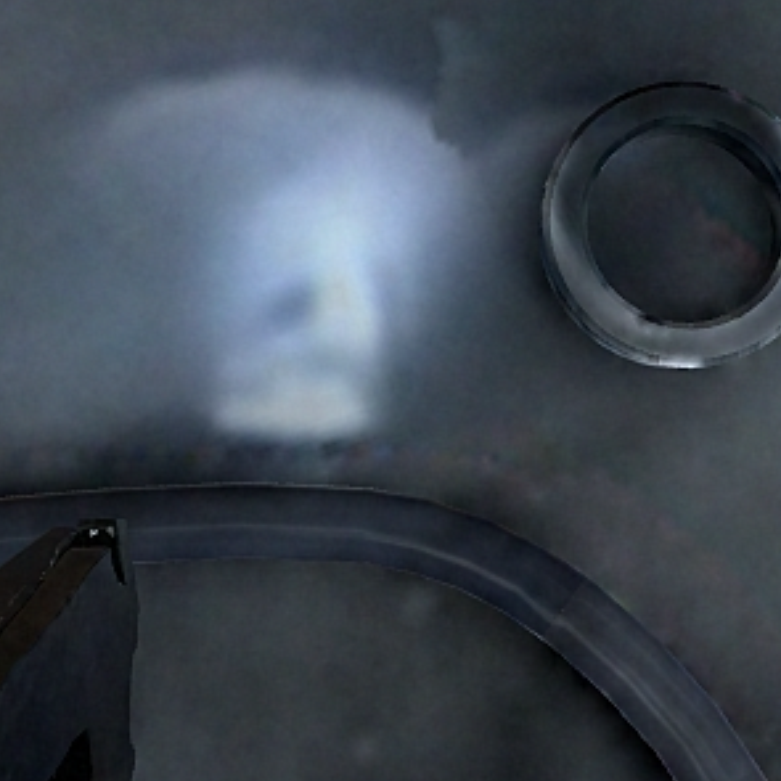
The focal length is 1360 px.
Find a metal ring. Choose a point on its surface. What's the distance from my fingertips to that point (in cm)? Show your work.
Where the fingertips would meet: pixel (463, 591), depth ≈ 9.7 cm
Metal ring: pixel (636, 117), depth ≈ 14.9 cm
Forward = object depth − fingertip depth = 14.9 − 9.7 = 5.2 cm
Right of the fingertips ≈ 1.8 cm
Down from the fingertips ≈ -4.0 cm
Distance = √(forward² + right² + down²) = √(5.2² + 1.8² + (-4.0)²) = 6.8 cm
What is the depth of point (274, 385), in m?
0.151
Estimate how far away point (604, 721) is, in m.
0.149
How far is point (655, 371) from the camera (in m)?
0.153
